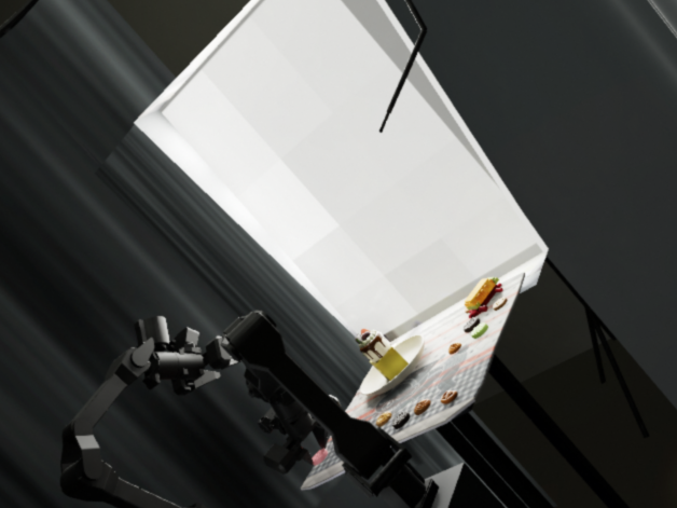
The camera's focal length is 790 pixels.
please estimate depth for the white plate at (375,383)
A rough figure will do. Tell me briefly.
=> The white plate at (375,383) sits 1.9 metres from the camera.
How far from the camera would you say the point at (356,47) is? A rough figure will do. Use a full sentence.
=> The camera is separated from the point at (356,47) by 1.8 metres.
From the camera's point of view, which is nearer: the point at (266,202) or the chocolate drip cake at (371,343)? Use a full sentence.
=> Looking at the point at (266,202) and the chocolate drip cake at (371,343), what sits nearer the lens is the chocolate drip cake at (371,343).
What's the range from the camera to the point at (467,460)? A rough figure will do. Use a full sentence.
=> The distance from the camera to the point at (467,460) is 2.0 metres.
How much more distant than the point at (412,7) is the point at (589,476)? A rough figure will do. Use a full sentence.
=> How much farther the point at (589,476) is than the point at (412,7) from the camera: 0.3 metres.
Is the point at (428,294) more in the foreground than the point at (221,351)?
=> Nope
